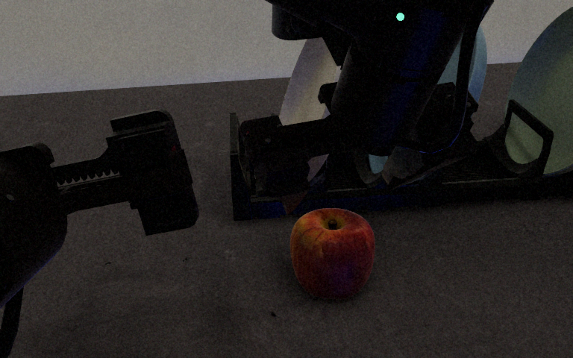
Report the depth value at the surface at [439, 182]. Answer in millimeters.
about 620 millimetres
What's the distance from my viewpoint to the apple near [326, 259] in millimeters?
about 469 millimetres
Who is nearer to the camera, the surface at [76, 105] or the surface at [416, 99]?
the surface at [416, 99]
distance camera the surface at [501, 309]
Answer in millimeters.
about 487 millimetres
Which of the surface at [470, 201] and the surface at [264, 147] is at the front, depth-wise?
the surface at [264, 147]
